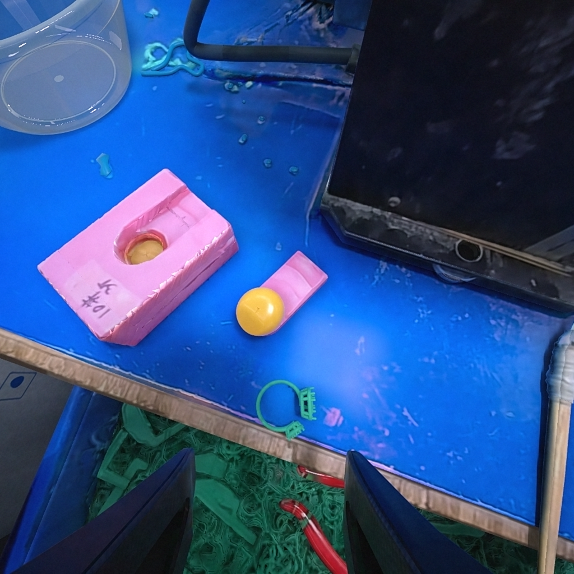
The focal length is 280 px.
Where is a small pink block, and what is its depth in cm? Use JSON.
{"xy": [262, 311], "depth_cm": 11.5}
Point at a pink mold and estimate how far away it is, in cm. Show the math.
Location: (142, 230)
Edge pixels: (76, 314), (204, 203)
Apparent span = √((204 − 76)² + (314 − 203)²) = 169 px
Physical span ≈ 7.0 cm
Depth = focal length × physical span ÷ apparent span = 280 × 7.0 ÷ 169 = 11.6 cm
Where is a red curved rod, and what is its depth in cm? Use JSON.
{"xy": [289, 503], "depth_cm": 20.4}
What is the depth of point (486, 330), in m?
0.136
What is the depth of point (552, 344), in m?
0.134
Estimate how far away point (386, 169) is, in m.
0.114
